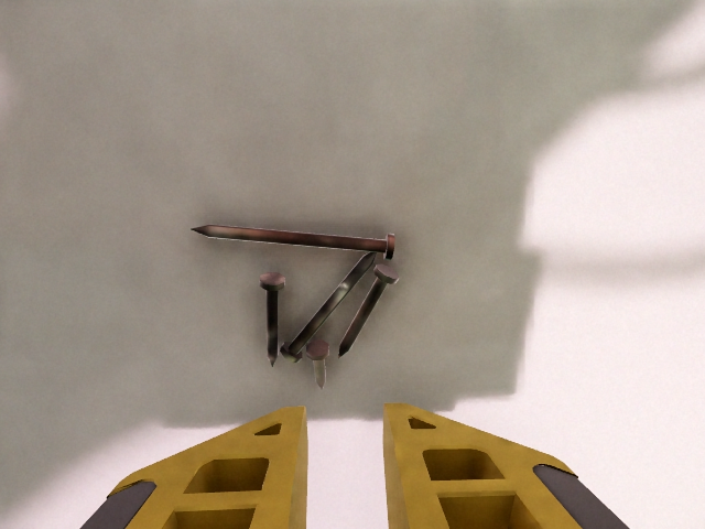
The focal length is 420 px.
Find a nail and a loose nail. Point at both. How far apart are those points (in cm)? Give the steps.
Nail: at (322, 348), depth ≈ 10.3 cm
Loose nail: at (288, 238), depth ≈ 9.1 cm
Difference across the image ≈ 2.7 cm
Depth difference = 10.3 − 9.1 = 1.2 cm
Total distance = √(difference across the image² + depth difference²) = √(2.7² + 1.2²) = 3.0 cm
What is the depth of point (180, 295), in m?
0.099
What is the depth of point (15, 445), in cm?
11.4
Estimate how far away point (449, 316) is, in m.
0.106
